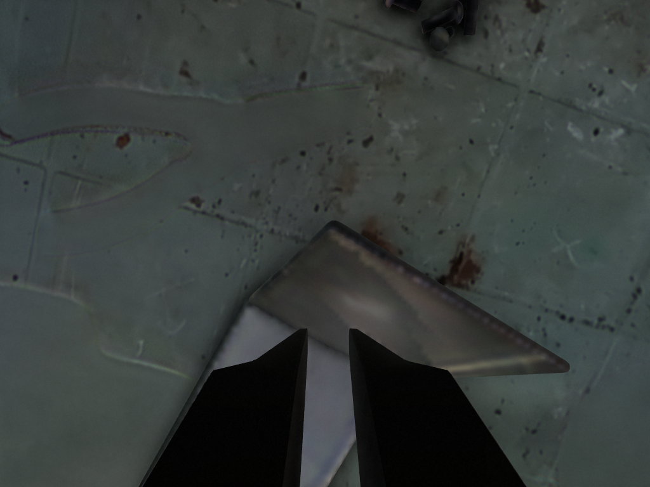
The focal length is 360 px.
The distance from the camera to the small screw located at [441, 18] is 0.149 meters.
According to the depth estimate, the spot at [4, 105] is 0.154 meters from the camera.
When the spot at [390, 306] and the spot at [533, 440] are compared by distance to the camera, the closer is the spot at [390, 306].
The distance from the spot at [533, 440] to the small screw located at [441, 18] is 0.219 meters.
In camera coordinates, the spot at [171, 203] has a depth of 0.165 meters.
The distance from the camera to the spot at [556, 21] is 0.157 meters.
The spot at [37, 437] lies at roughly 0.183 meters from the camera.
